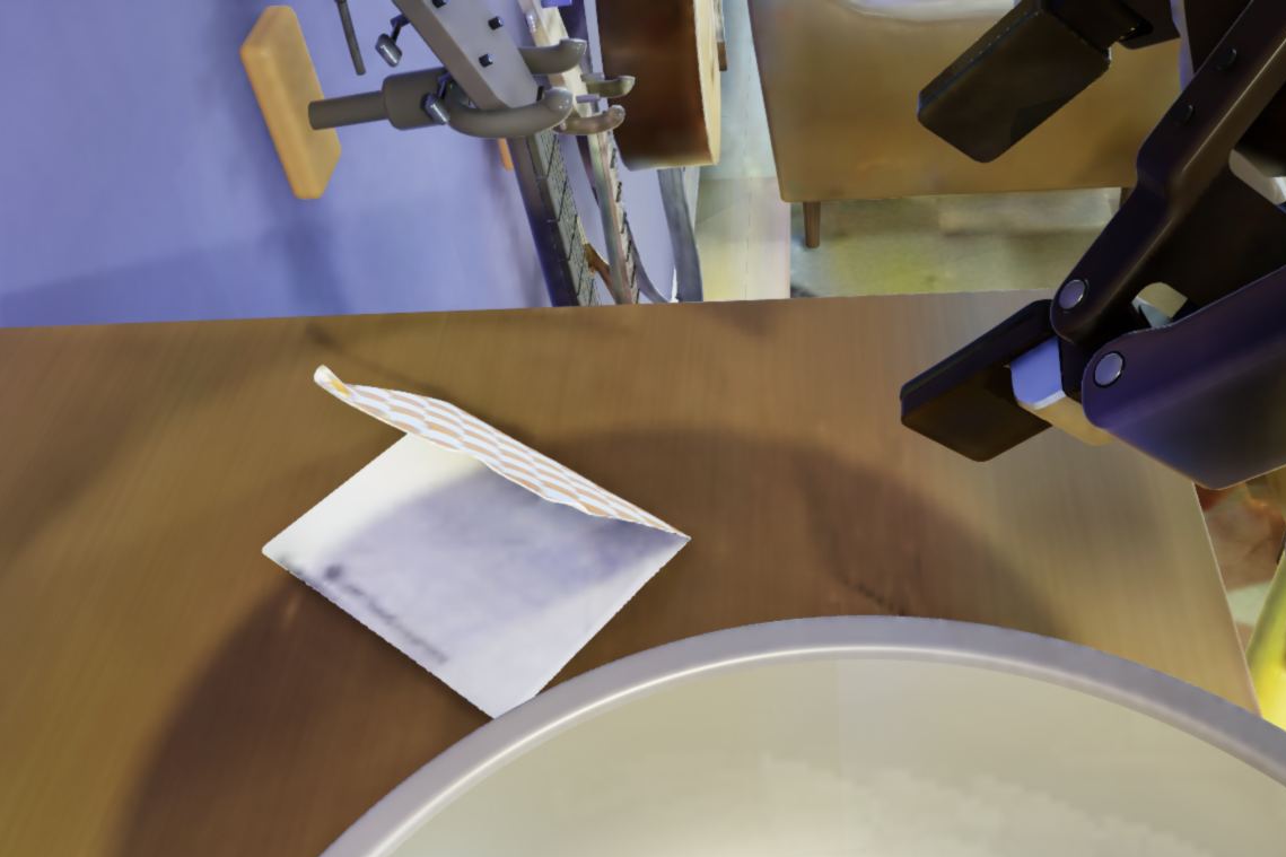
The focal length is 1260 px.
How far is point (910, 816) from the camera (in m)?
0.222
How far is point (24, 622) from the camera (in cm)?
32.1
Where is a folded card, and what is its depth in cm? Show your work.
Pixel: (495, 601)
Edge pixels: (396, 647), (512, 438)
Size in the image = √((512 - 396)² + (647 - 438)²) = 239 px
True size ≈ 6.2 cm
Distance = focal length · true size / size in the image = 1260 · 6.2 / 239 = 32.7 cm
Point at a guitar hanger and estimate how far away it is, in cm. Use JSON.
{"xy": [270, 64], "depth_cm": 71.4}
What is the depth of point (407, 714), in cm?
29.2
